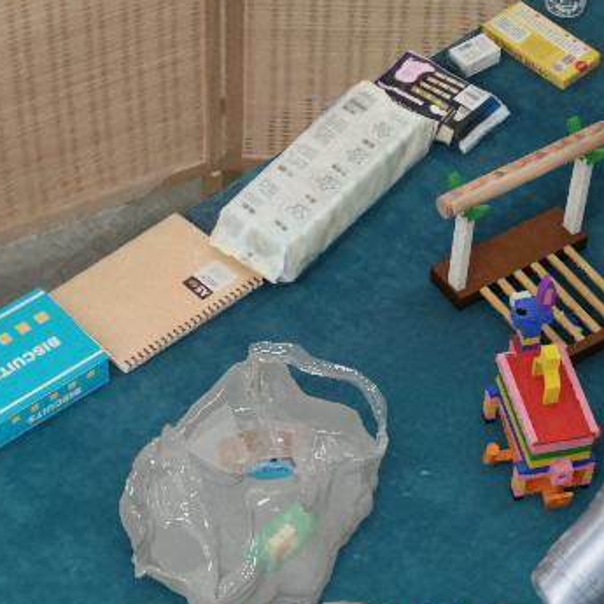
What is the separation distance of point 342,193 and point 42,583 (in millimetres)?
636

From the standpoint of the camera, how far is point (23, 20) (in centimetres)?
312.8

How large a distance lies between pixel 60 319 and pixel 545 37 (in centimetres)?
83.7

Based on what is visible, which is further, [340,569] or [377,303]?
[377,303]

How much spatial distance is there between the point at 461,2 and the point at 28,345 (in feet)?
3.978

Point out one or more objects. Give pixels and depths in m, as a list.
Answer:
- brown slatted rack (471, 272): 2.499 m
- blue cookie box (30, 363): 2.354 m
- long white tissue pack (380, 135): 2.591 m
- plastic bag (195, 494): 2.086 m
- tan rod (477, 188): 2.357 m

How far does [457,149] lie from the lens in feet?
8.770

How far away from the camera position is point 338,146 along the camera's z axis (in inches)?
101.37

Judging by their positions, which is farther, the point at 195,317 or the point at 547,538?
the point at 195,317

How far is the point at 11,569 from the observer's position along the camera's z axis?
222.4 cm

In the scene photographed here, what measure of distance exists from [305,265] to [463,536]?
42.1cm

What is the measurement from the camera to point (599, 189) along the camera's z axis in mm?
2633

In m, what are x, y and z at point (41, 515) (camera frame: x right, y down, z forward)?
(-0.293, 0.240, 2.272)

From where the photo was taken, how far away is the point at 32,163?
3.364 metres

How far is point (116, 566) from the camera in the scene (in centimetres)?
223.2

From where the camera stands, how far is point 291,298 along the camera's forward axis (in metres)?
2.494

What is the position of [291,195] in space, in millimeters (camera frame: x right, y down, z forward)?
(-13, -133, 2510)
